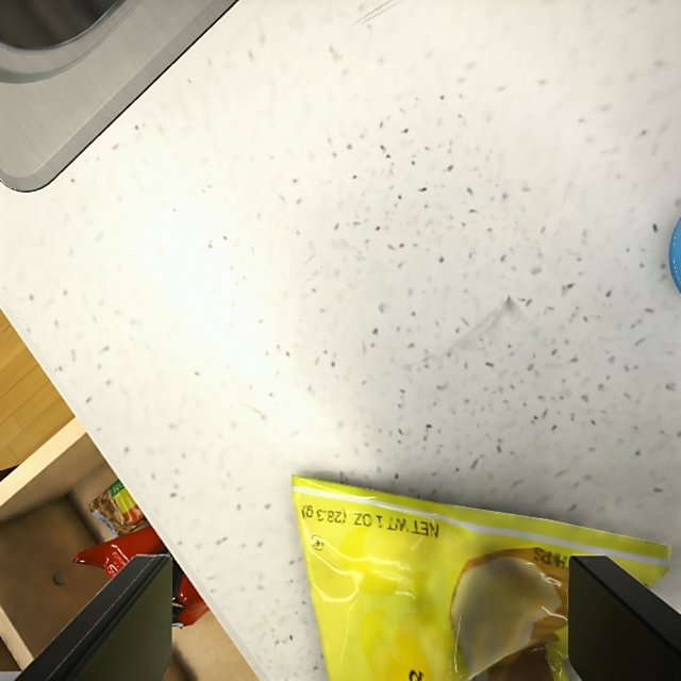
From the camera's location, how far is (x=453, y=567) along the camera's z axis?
141 millimetres

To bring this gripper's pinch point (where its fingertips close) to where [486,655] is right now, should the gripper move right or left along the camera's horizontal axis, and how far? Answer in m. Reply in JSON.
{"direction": "right", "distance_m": 0.039}

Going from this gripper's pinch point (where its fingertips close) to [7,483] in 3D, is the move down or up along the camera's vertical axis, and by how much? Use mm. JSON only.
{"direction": "down", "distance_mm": 43}

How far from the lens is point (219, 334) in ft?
0.637

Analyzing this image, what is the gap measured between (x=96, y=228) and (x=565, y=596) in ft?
0.785

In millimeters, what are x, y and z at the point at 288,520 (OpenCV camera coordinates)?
(-22, 78, 188)

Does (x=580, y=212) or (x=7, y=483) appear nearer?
(x=580, y=212)

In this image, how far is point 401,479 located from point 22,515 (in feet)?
1.062

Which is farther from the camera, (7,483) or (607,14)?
(7,483)

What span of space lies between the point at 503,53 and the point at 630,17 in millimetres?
48

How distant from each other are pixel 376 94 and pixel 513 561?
0.185 meters

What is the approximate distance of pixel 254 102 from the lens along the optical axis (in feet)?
0.632

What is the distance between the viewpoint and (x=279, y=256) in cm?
19.0

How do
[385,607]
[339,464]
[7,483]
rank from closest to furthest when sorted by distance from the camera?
[385,607]
[339,464]
[7,483]

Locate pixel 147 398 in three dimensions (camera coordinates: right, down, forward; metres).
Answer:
(-0.089, 0.027, 0.200)

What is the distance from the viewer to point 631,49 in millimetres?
168

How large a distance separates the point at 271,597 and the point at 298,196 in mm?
175

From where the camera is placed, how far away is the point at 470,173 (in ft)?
0.582

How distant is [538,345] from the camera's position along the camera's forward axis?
0.566ft

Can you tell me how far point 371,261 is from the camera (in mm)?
184

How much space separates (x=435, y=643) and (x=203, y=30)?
26.0 centimetres

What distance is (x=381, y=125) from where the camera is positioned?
183mm

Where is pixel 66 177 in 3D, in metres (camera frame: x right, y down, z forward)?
(-0.131, -0.078, 0.207)

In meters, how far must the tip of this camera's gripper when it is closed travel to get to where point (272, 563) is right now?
0.112

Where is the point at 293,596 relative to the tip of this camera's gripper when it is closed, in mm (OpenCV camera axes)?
(-26, 60, 94)

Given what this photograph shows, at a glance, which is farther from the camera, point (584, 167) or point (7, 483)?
point (7, 483)

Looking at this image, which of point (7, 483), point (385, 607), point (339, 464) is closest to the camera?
point (385, 607)
